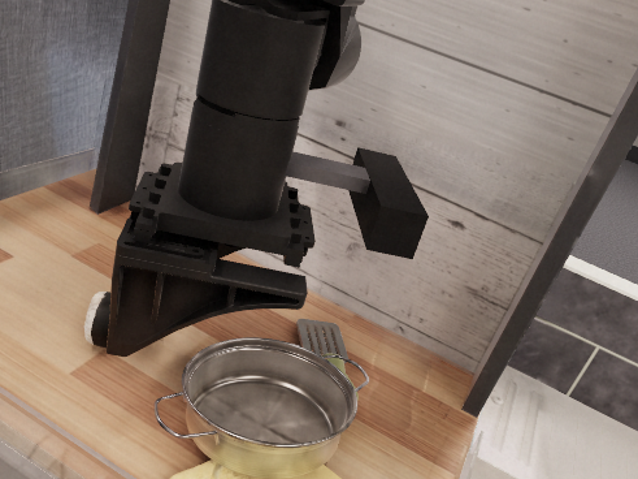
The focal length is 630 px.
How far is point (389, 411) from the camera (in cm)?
41.3
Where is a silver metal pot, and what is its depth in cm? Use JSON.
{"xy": [282, 389], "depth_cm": 39.5}
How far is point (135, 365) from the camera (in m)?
0.386
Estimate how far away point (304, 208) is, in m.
0.383
